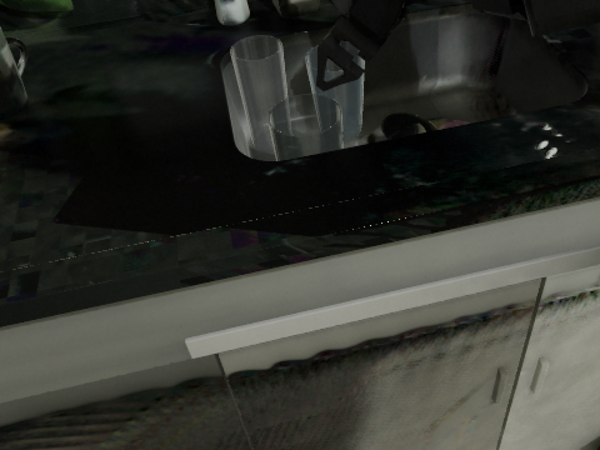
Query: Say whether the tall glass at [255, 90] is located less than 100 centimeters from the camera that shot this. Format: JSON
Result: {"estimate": true}
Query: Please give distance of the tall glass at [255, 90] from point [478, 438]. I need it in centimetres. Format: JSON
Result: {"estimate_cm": 70.9}
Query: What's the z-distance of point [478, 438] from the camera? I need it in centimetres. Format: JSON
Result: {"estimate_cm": 103.8}
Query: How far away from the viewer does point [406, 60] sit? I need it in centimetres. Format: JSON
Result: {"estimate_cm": 95.1}
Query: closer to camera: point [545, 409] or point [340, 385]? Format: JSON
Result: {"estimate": "point [340, 385]"}
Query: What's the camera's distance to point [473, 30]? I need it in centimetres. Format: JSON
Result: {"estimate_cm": 93.8}
